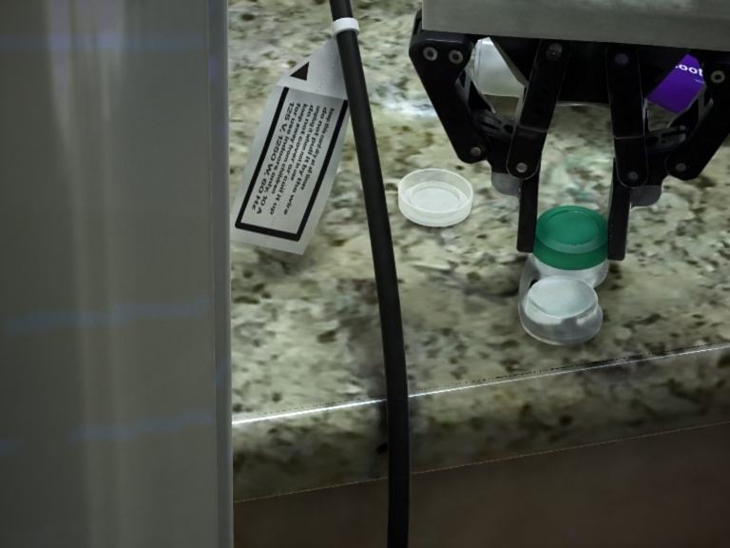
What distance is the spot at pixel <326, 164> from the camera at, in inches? 39.4
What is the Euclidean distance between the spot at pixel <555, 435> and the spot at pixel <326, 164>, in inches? 5.6
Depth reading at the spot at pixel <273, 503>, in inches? 39.1
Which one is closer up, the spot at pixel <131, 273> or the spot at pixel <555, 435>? spot at pixel <131, 273>
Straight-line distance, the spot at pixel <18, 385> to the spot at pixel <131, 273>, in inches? 2.1
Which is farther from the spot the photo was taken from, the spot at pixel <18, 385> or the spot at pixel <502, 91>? spot at pixel <502, 91>
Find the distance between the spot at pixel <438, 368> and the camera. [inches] 37.8
